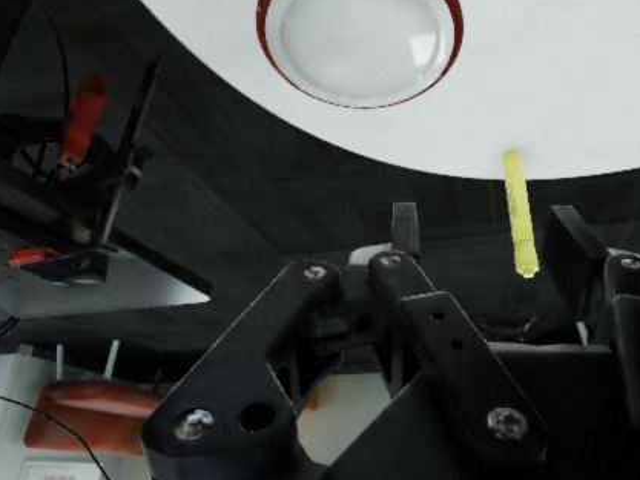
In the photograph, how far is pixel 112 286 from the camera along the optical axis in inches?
22.93

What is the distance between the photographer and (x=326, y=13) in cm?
20.7

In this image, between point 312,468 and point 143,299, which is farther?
point 143,299

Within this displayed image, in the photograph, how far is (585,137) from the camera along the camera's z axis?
1.320 ft

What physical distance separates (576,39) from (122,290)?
20.62 inches

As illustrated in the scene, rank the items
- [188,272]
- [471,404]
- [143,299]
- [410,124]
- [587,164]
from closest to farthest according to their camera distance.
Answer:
[471,404], [410,124], [587,164], [188,272], [143,299]

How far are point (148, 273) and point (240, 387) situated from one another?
1.586ft

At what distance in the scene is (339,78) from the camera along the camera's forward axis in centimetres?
24.1

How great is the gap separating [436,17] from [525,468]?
0.185 meters

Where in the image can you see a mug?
(378, 36)

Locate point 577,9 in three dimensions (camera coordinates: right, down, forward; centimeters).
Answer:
(16.5, -14.8, 29.1)

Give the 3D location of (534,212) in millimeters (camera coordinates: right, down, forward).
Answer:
(883, -114, 1913)

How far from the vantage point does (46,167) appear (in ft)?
6.096

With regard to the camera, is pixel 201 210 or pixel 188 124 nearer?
pixel 188 124

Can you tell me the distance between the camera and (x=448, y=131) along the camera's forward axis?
411mm

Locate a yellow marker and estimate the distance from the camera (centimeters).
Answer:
[521, 229], 39.2 centimeters

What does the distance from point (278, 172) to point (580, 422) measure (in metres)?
1.733

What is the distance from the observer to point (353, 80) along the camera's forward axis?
9.48 inches

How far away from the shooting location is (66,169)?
0.509 meters
